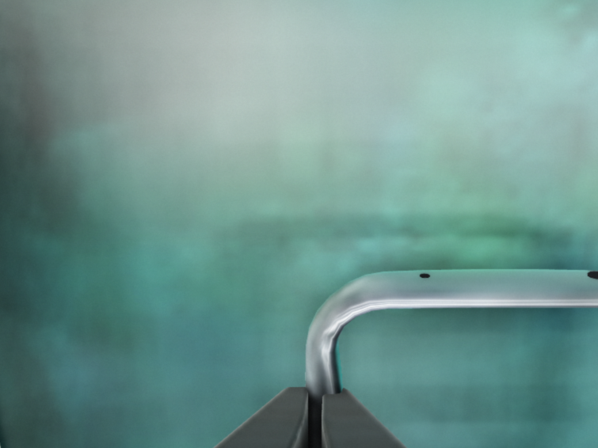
- How much distance separates the camera from the point at (90, 420)?
- Its depth is about 10.8 centimetres.
- What depth would a depth sensor at the camera report for the point at (103, 15)?
- Depth: 8.9 centimetres.
- Estimate the camera's range to the point at (248, 139).
- I'd say 9.4 centimetres.
- Determine whether the point at (11, 326) is located at a distance greater than 7 centimetres from the camera.
- Yes.
- I want to know how far the point at (378, 82) is from the camera.
- The camera is 9.1 centimetres from the point at (378, 82).
